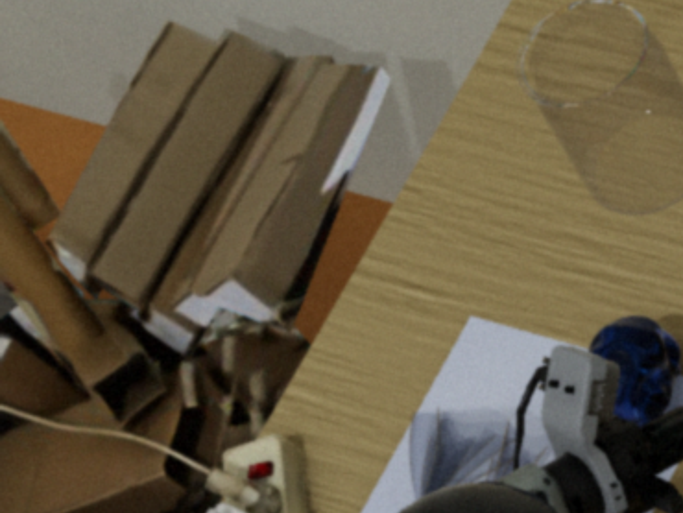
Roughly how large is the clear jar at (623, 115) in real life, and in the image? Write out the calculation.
Actual size ≈ 17.2 cm
Opposite edges: (557, 11), (678, 202)
Apparent size = √((678 - 557)² + (202 - 11)²) = 226 px
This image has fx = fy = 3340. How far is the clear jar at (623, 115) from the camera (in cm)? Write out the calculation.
Distance = focal length × actual size / apparent size = 3340 × 17.2 / 226 = 254.2 cm
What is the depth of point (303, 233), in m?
3.049
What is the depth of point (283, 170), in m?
3.074
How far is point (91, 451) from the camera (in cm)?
317.7
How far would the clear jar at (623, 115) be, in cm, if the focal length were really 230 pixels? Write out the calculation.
Distance = focal length × actual size / apparent size = 230 × 17.2 / 226 = 17.5 cm
